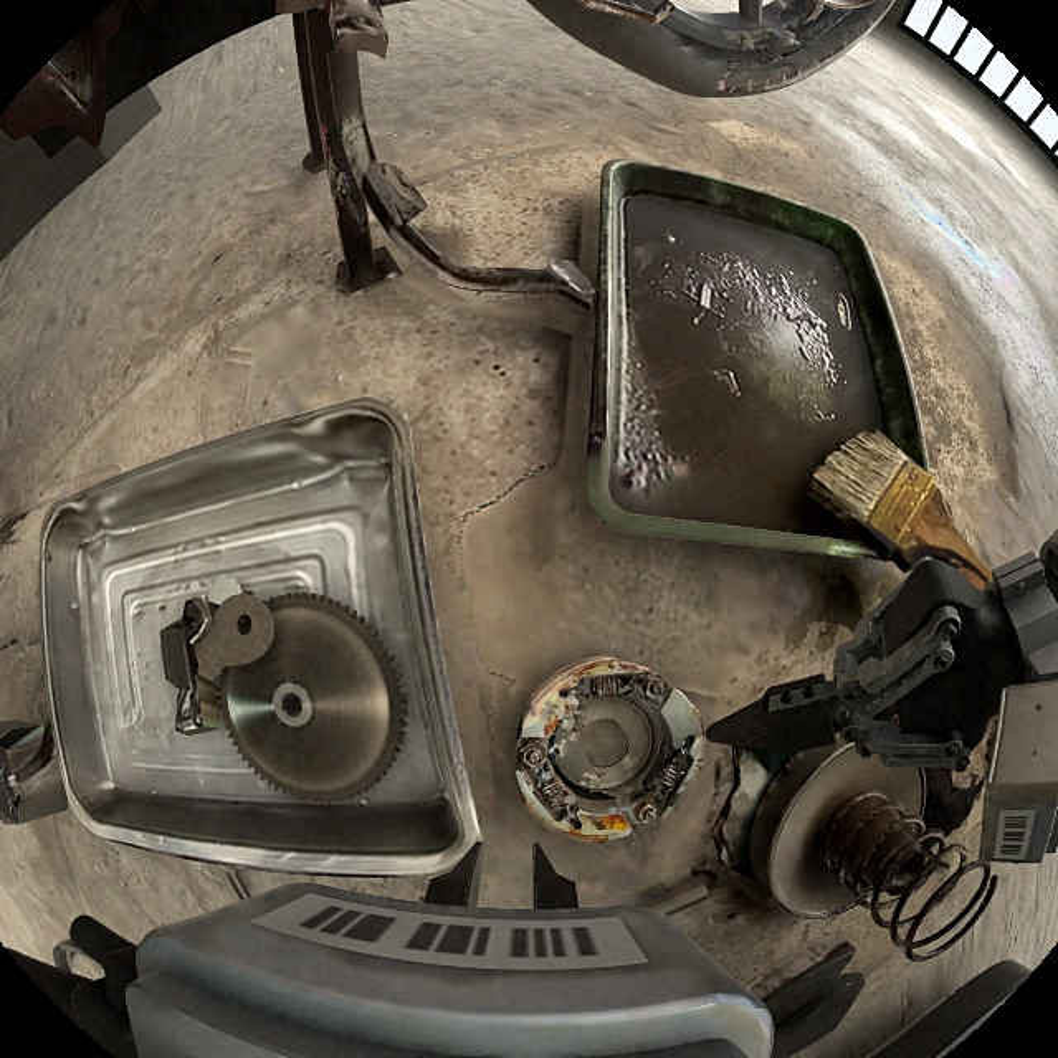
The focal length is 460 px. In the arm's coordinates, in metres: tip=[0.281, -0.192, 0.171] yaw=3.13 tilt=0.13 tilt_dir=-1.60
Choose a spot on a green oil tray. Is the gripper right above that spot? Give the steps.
Green oil tray: at (706, 425)
Going straight down, the gripper lands at: (514, 770)
Gap right in the image: about 0.114 m
Gap up in the image: about 0.194 m
Image right, in the arm's axes = (cos(yaw), sin(yaw)) = (cos(3.13), sin(3.13)) = (-1.000, 0.012)
Image up, in the arm's axes = (-sin(yaw), cos(yaw)) = (-0.012, -1.000)
Move = gap right * image right + gap up * image up = 0.114 * (-1.000, 0.012) + 0.194 * (-0.012, -1.000) = (-0.116, -0.193) m
New position = tip + move = (0.281, -0.192) + (-0.116, -0.193) = (0.165, -0.385) m
Distance to move = sqrt((-0.116)^2 + (-0.193)^2) = 0.225 m
Lined up (within 0.02 m)? 0.225 >= 0.02, so no
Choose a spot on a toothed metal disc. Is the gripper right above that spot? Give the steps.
Toothed metal disc: at (339, 648)
Going straight down, the gripper lands at: (514, 770)
Gap right in the image: about -0.094 m
Gap up in the image: about 0.066 m
Image right, in the arm's axes = (cos(yaw), sin(yaw)) = (cos(3.13), sin(3.13)) = (-1.000, 0.012)
Image up, in the arm's axes = (-sin(yaw), cos(yaw)) = (-0.012, -1.000)
Move = gap right * image right + gap up * image up = -0.094 * (-1.000, 0.012) + 0.066 * (-0.012, -1.000) = (0.093, -0.067) m
New position = tip + move = (0.281, -0.192) + (0.093, -0.067) = (0.374, -0.259) m
Distance to move = sqrt(0.093^2 + (-0.067)^2) = 0.115 m
Lined up (within 0.02 m)? 0.115 >= 0.02, so no
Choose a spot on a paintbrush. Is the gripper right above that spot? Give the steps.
Paintbrush: at (865, 481)
Going straight down, the gripper lands at: (514, 770)
Gap right in the image: about 0.208 m
Gap up in the image: about 0.155 m
Image right, in the arm's axes = (cos(yaw), sin(yaw)) = (cos(3.13), sin(3.13)) = (-1.000, 0.012)
Image up, in the arm's axes = (-sin(yaw), cos(yaw)) = (-0.012, -1.000)
Move = gap right * image right + gap up * image up = 0.208 * (-1.000, 0.012) + 0.155 * (-0.012, -1.000) = (-0.210, -0.153) m
New position = tip + move = (0.281, -0.192) + (-0.210, -0.153) = (0.071, -0.345) m
Distance to move = sqrt((-0.210)^2 + (-0.153)^2) = 0.260 m
Lined up (within 0.02 m)? 0.260 >= 0.02, so no
